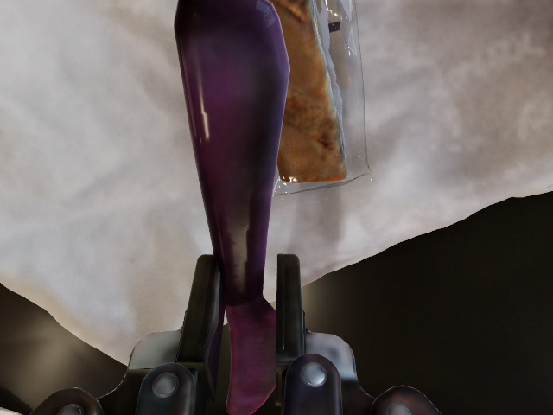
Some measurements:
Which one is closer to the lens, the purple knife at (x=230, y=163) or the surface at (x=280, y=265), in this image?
the purple knife at (x=230, y=163)
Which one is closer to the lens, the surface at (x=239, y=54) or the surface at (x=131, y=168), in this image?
the surface at (x=239, y=54)
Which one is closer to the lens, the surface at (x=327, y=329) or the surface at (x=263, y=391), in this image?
the surface at (x=263, y=391)
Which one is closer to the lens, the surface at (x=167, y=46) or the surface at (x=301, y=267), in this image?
the surface at (x=167, y=46)
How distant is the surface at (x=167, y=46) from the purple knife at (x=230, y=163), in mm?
83 mm
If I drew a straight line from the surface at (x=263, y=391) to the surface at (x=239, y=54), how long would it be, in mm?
142 mm
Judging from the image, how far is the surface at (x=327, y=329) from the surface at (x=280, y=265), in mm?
165 mm
